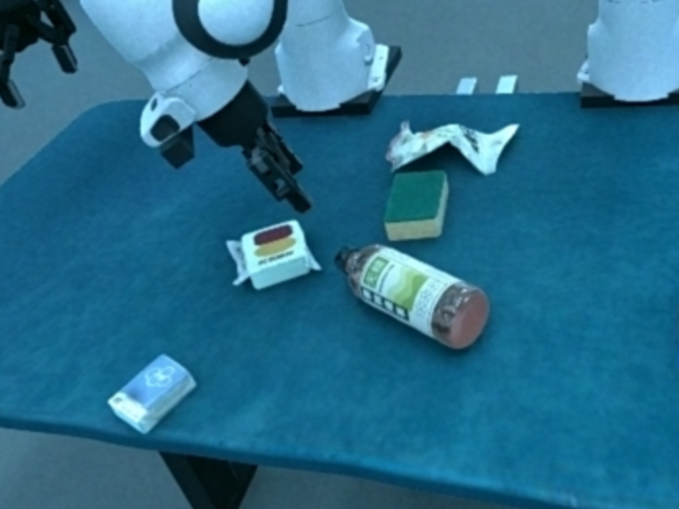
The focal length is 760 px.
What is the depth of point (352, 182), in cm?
106.4
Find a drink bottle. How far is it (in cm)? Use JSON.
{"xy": [380, 274], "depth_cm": 80.0}
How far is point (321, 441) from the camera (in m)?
0.713
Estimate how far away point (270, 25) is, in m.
0.693
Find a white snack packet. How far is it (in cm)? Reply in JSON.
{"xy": [264, 259], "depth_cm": 90.5}
